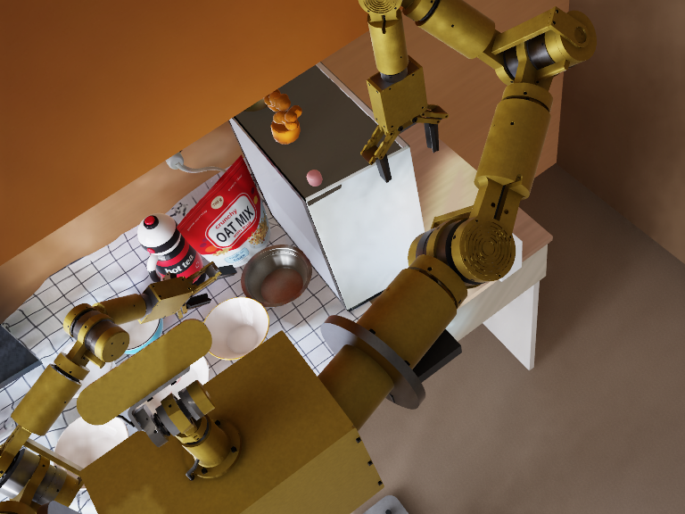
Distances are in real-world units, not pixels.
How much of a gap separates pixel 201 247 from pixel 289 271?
8.50 inches

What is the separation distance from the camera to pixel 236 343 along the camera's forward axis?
164.7 centimetres

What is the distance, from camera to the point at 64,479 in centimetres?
124.5

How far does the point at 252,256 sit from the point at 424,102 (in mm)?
669

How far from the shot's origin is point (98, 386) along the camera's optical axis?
2.478 ft

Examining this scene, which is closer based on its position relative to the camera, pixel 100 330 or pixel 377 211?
pixel 100 330

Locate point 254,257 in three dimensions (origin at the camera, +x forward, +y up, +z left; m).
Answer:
(1.714, -0.001, 0.207)

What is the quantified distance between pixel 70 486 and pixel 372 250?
711mm

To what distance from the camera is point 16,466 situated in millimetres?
1206

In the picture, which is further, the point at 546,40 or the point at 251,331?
the point at 251,331

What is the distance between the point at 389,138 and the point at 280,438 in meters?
0.565

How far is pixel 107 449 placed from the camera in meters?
1.566

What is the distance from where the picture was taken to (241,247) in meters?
1.730

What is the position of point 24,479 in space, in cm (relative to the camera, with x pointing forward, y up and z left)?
(120.3, -36.7, 52.5)

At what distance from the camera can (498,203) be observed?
104.5 cm

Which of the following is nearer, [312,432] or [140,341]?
[312,432]

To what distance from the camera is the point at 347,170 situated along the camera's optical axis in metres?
1.323
